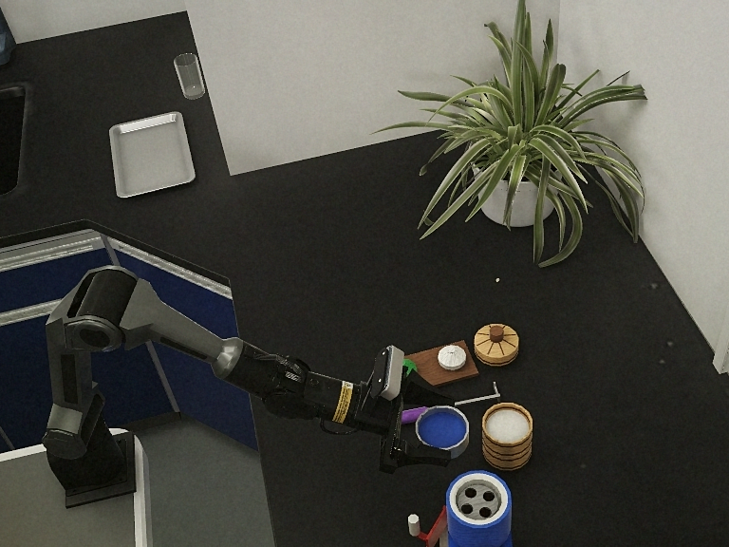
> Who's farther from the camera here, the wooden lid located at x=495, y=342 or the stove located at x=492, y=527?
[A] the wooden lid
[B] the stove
[A]
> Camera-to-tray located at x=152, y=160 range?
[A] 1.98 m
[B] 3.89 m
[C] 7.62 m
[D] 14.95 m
[A]
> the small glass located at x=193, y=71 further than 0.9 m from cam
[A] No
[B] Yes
[B]
